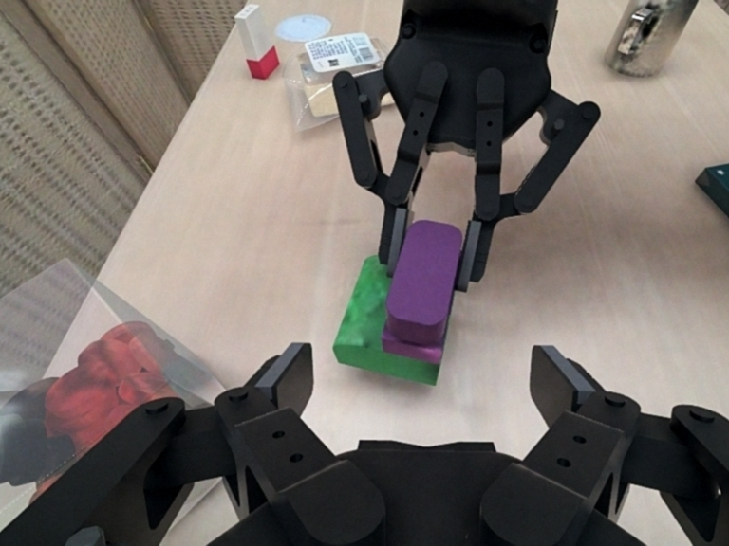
Operator: From the camera, how far is the purple toy block at pixel 426,256?
Robot: 17.9 cm
Operator: Estimate the distance that separates the silver metal pot at pixel 650,27 and the spot at pixel 425,9.
Robot: 37.3 cm
Operator: Measure how much further back the white round disc at pixel 292,32 is relative to the spot at pixel 659,111.
Robot: 15.1 cm
Operator: Measure how far the purple toy block at pixel 426,256 and the small rectangular block at pixel 263,66 are from each other.
Robot: 39.0 cm
